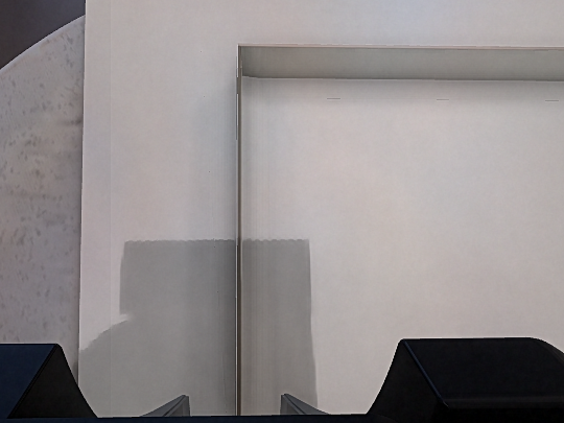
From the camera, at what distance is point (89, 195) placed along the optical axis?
213 millimetres

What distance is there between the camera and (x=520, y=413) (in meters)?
0.045

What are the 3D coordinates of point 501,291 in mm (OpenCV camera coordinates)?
(115, 42, 226)

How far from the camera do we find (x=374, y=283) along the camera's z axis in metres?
0.219

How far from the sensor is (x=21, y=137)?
221 millimetres

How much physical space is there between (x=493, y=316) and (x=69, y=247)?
0.231 meters

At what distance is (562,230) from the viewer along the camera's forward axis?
240 millimetres

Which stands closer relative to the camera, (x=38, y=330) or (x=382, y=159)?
(x=38, y=330)

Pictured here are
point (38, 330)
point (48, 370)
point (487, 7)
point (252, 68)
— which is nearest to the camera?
point (48, 370)

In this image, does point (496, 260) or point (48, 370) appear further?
point (496, 260)

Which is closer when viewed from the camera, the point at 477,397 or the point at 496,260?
the point at 477,397

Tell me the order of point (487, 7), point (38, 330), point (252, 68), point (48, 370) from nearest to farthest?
point (48, 370), point (38, 330), point (252, 68), point (487, 7)

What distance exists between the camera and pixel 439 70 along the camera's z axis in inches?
9.63

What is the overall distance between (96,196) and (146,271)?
51 millimetres

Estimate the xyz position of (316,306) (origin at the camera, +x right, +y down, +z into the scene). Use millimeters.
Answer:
(17, 49, 212)

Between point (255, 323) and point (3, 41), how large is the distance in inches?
51.14

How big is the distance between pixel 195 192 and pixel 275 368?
0.102 m

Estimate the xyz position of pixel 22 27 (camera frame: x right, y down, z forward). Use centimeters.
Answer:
(-76.6, -54.3, 108.4)

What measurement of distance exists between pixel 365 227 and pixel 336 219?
0.62 inches

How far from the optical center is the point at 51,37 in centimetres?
24.0

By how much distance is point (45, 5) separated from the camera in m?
1.111

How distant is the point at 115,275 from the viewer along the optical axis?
0.204 m

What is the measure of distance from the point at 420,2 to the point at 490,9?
0.151ft
